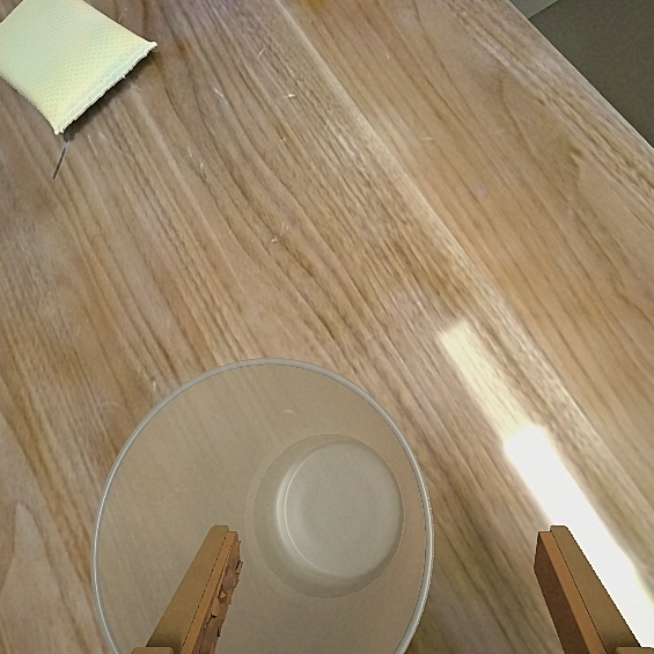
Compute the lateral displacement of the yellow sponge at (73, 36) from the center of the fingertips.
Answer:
It's 7.5 in left.
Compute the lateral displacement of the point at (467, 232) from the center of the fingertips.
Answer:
It's 1.7 in right.
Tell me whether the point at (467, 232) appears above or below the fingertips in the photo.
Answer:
The point at (467, 232) appears above the fingertips in the photo.
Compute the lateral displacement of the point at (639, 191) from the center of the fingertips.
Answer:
It's 4.9 in right.
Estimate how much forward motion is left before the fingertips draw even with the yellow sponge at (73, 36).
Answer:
About 10.0 in, forward only.
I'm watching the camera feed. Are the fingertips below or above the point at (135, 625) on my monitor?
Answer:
In the shot, the fingertips are above the point at (135, 625).
